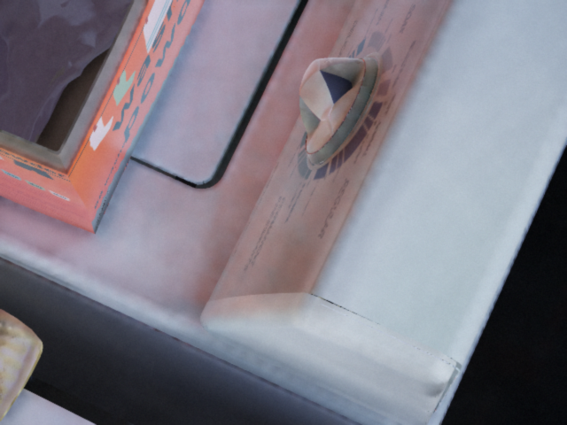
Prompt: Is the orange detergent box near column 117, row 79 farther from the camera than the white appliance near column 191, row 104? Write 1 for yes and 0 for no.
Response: 0

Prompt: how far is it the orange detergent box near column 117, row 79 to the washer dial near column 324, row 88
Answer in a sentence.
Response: The distance separating the orange detergent box near column 117, row 79 and the washer dial near column 324, row 88 is roughly 11.9 centimeters.

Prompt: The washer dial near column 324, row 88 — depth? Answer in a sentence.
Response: Measured from the camera, the washer dial near column 324, row 88 is 97.9 centimeters away.

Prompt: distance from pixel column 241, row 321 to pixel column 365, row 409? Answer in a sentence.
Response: The distance separating pixel column 241, row 321 and pixel column 365, row 409 is roughly 12.2 centimeters.

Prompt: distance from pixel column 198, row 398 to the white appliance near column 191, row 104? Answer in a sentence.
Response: The distance separating pixel column 198, row 398 and the white appliance near column 191, row 104 is roughly 34.3 centimeters.

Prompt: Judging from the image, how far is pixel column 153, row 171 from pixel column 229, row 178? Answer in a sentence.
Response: Pixel column 153, row 171 and pixel column 229, row 178 sit about 4.5 centimeters from each other.

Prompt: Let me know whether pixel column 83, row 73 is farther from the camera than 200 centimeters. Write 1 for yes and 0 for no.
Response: 0

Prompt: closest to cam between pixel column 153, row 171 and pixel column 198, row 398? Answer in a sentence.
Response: Comparing how far pixel column 153, row 171 and pixel column 198, row 398 are from the camera, the nearer is pixel column 153, row 171.

